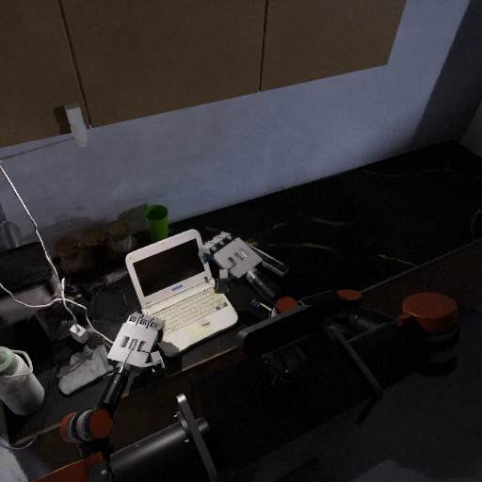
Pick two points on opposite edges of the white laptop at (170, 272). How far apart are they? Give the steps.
Real size ≈ 22.3 cm
Opposite edges: (159, 242), (181, 301)
Size in pixels = √((181 - 159)² + (301 - 242)²) = 63 px
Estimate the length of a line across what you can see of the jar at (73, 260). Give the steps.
Real size ≈ 7.4 cm
Opposite edges: (62, 263), (83, 258)
Size in pixels = √((83 - 62)² + (263 - 258)²) = 22 px
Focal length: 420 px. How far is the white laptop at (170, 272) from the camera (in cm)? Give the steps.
Distance from the camera = focal length · real size / size in pixels = 420 · 22.3 / 63 = 148.7 cm
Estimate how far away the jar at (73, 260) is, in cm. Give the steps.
Distance from the camera = focal length · real size / size in pixels = 420 · 7.4 / 22 = 141.3 cm
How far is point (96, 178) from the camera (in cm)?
141.6
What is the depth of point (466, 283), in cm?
219.9
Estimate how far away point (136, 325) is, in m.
1.180
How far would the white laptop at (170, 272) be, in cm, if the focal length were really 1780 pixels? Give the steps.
Distance from the camera = focal length · real size / size in pixels = 1780 · 22.3 / 63 = 630.1 cm
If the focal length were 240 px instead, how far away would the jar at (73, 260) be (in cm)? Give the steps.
Distance from the camera = focal length · real size / size in pixels = 240 · 7.4 / 22 = 80.7 cm
